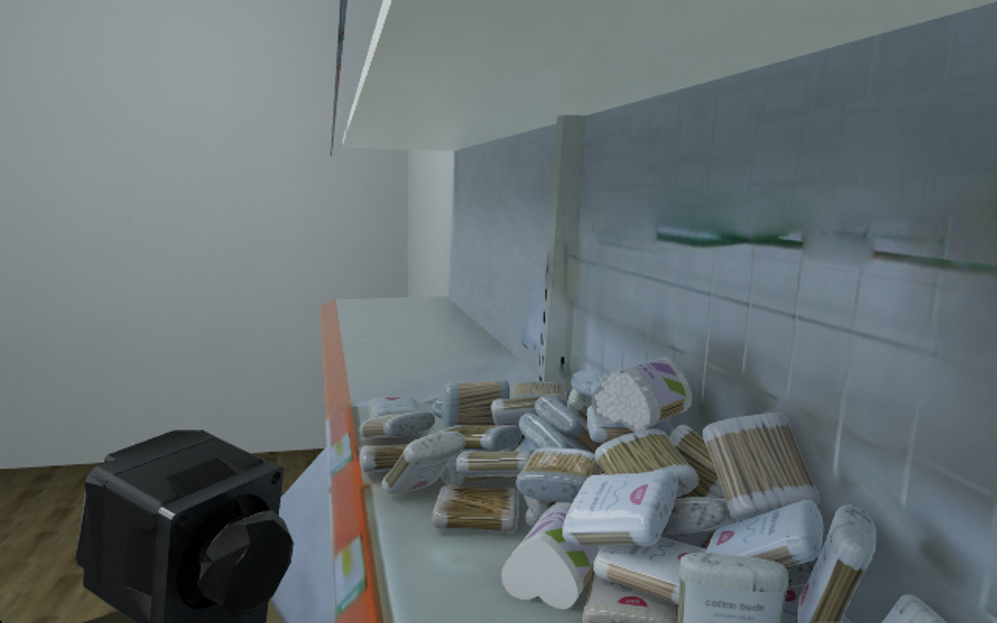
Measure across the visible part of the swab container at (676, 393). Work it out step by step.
Physical span ≈ 5.4 cm
Opposite edges: (652, 359), (676, 413)
Apparent span = √((676 - 652)² + (413 - 359)²) = 59 px
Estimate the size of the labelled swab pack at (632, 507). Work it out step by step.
Physical span ≈ 7.6 cm
Opposite edges: (570, 507), (672, 507)
Apparent span = 672 - 570 = 102 px
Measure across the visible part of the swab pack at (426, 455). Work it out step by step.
Physical span ≈ 8.1 cm
Opposite edges: (396, 493), (447, 431)
Apparent span = √((447 - 396)² + (493 - 431)²) = 80 px
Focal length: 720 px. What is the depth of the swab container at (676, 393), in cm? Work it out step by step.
Distance = focal length × physical span / apparent span = 720 × 5.4 / 59 = 65.9 cm
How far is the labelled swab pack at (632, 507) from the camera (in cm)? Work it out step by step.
Distance = focal length × physical span / apparent span = 720 × 7.6 / 102 = 53.6 cm
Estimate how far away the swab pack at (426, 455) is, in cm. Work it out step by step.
Distance = focal length × physical span / apparent span = 720 × 8.1 / 80 = 72.9 cm
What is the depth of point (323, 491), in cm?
131.2
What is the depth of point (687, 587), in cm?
45.3
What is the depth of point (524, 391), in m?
0.84
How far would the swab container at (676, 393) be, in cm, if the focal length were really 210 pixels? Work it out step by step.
Distance = focal length × physical span / apparent span = 210 × 5.4 / 59 = 19.2 cm
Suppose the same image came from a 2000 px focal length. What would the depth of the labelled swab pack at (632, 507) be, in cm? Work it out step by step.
Distance = focal length × physical span / apparent span = 2000 × 7.6 / 102 = 149.0 cm
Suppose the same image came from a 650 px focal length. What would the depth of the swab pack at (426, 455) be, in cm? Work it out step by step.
Distance = focal length × physical span / apparent span = 650 × 8.1 / 80 = 65.8 cm
